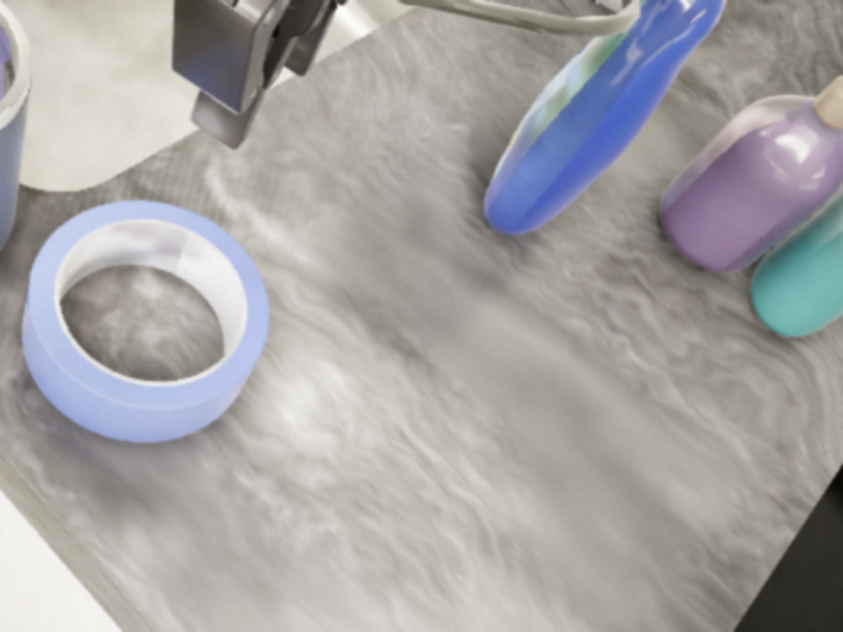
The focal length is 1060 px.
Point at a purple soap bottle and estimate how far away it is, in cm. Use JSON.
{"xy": [812, 155], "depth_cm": 55.9}
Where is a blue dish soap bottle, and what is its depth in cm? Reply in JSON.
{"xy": [585, 132], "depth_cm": 50.8}
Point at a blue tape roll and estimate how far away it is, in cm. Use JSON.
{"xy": [176, 415], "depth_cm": 44.8}
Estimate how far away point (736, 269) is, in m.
0.63
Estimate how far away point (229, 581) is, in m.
0.45
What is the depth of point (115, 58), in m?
0.76
